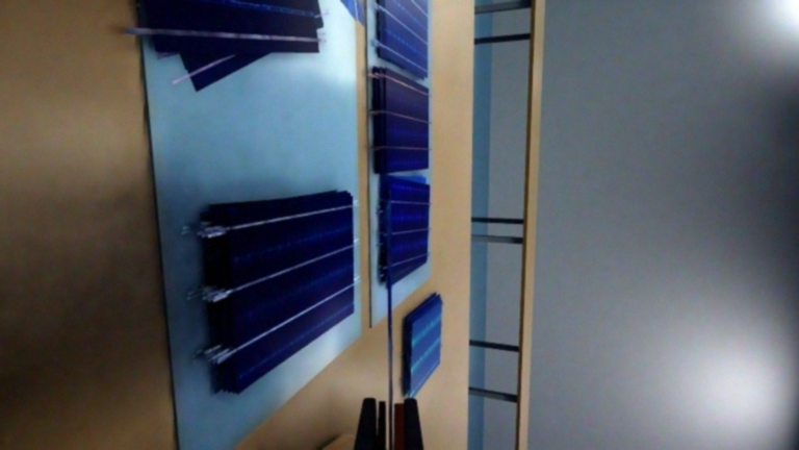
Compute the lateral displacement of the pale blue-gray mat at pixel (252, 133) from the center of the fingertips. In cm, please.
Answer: left 9.3
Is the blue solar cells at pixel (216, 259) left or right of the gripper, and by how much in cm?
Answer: left 10.3
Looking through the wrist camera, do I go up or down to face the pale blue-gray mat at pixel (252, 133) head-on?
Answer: up
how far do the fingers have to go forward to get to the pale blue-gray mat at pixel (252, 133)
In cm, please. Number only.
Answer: 18.0
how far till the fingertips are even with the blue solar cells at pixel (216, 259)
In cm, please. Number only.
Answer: 12.2
